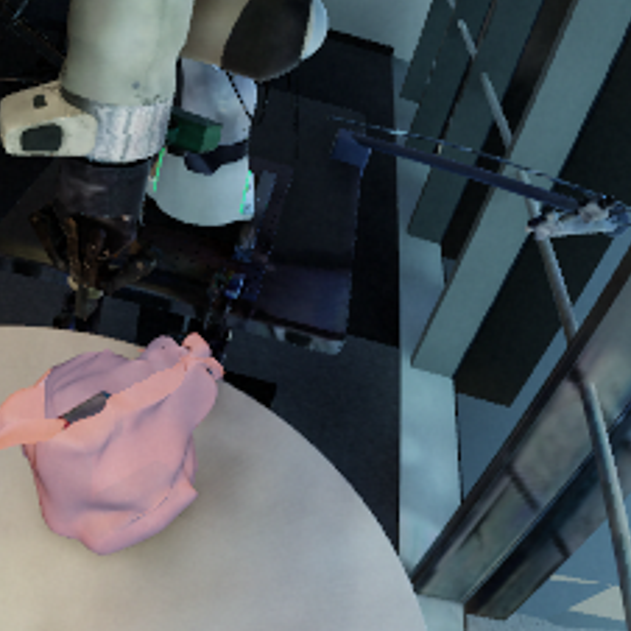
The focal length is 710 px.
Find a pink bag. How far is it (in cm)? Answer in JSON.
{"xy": [143, 456], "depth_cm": 67.0}
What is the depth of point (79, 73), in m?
0.451
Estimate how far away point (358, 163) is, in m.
1.488
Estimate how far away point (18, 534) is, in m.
0.719
